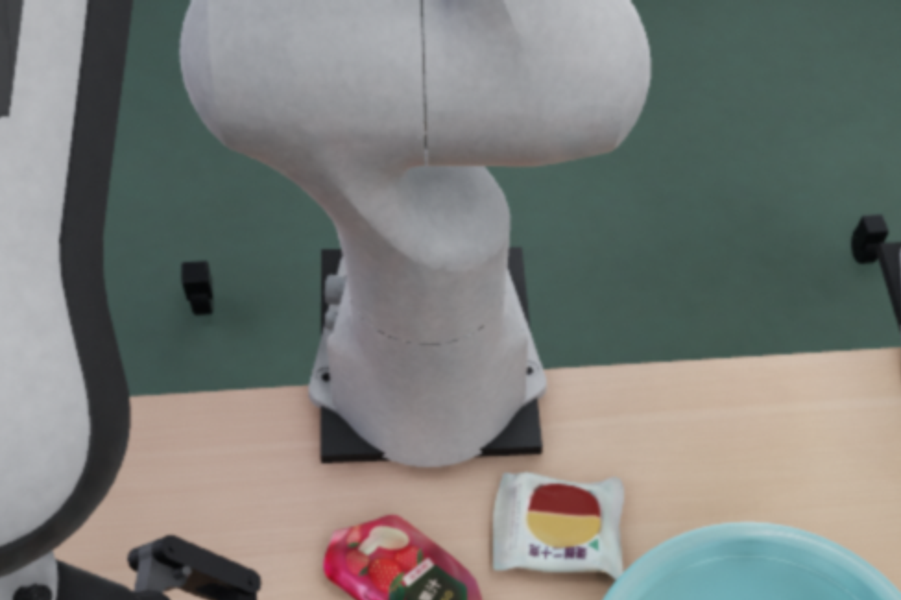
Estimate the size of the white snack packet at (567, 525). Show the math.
True span ≈ 9.5 cm
Edge pixels: (492, 522), (618, 528)
Apparent span = √((618 − 492)² + (528 − 522)²) = 126 px
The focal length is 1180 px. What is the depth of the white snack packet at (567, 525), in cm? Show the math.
Distance from the camera = focal length × true span ÷ apparent span = 1180 × 9.5 ÷ 126 = 89.0 cm
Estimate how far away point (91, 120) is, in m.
0.326
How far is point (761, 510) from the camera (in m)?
0.936
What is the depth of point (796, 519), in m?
0.936
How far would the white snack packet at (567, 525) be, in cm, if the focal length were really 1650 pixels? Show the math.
Distance from the camera = focal length × true span ÷ apparent span = 1650 × 9.5 ÷ 126 = 124.4 cm
